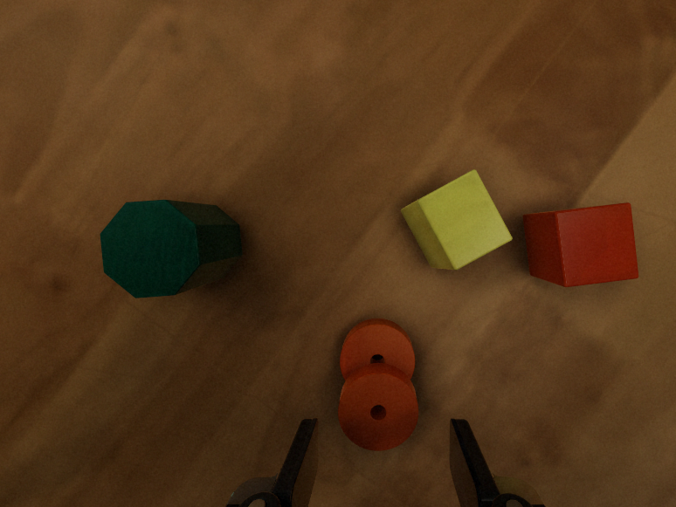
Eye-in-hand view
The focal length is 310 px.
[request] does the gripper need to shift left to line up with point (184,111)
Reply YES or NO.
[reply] YES.
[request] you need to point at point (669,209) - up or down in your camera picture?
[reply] up
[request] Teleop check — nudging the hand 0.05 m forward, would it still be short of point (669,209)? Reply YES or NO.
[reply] NO.
